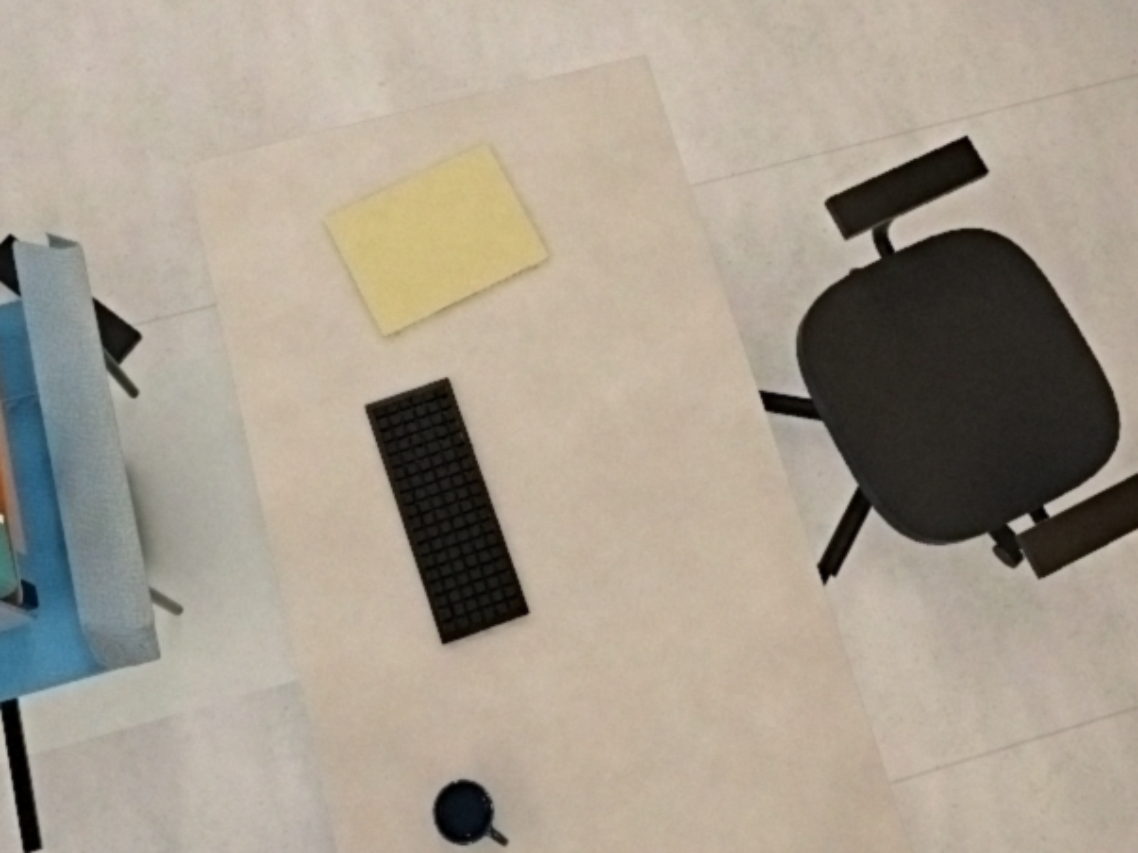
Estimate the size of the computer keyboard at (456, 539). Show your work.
True span ≈ 36.0 cm
Edges: (406, 390), (486, 629)
Apparent span = √((486 - 406)² + (629 - 390)²) = 252 px
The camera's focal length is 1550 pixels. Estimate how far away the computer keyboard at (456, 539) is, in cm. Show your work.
Depth = focal length × true span / apparent span = 1550 × 36.0 / 252 = 221.4 cm
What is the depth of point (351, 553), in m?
2.21
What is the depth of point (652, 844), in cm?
209.5
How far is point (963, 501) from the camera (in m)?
2.51
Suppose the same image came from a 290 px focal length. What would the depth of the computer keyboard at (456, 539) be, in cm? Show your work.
Depth = focal length × true span / apparent span = 290 × 36.0 / 252 = 41.4 cm
